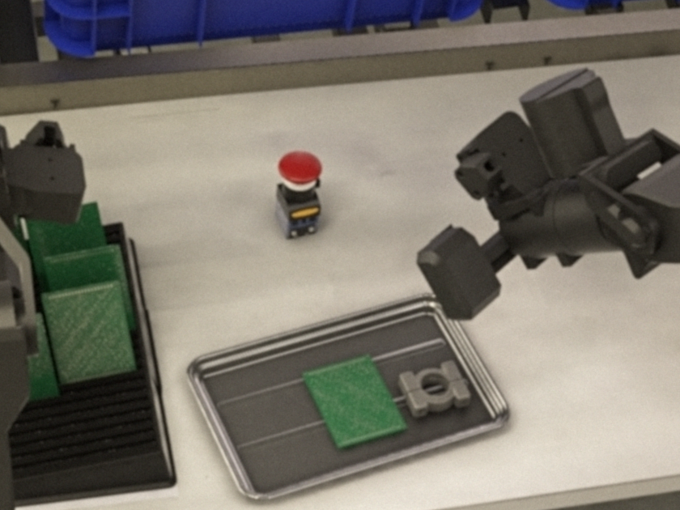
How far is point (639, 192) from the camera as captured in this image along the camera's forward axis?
4.328ft

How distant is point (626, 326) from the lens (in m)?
1.668

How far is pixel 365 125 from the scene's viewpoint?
1806 millimetres

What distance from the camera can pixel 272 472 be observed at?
60.55 inches

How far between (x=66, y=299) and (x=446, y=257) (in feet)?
1.010

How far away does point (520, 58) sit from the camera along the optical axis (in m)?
1.862

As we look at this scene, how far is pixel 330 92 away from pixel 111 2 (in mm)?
227

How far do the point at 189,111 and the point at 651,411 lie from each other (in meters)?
0.510

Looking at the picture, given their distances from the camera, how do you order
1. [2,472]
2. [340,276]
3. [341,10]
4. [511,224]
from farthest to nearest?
[341,10]
[340,276]
[511,224]
[2,472]

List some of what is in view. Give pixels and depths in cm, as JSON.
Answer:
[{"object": "grey metal tray", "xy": [265, 378], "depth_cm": 159.9}, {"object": "grey block", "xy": [408, 384], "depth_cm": 158.6}, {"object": "green circuit board", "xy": [80, 359], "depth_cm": 154.7}]

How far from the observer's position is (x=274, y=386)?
159.4 cm

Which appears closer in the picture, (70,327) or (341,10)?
(70,327)

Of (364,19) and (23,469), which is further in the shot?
(364,19)

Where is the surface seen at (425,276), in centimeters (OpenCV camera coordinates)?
(6.3, 1.6, 144.7)

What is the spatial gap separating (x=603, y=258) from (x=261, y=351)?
1.065ft

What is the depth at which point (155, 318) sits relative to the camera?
1.635 meters

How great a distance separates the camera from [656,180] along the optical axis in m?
1.326

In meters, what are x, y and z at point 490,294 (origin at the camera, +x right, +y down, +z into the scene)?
(0.112, 0.029, 1.448)
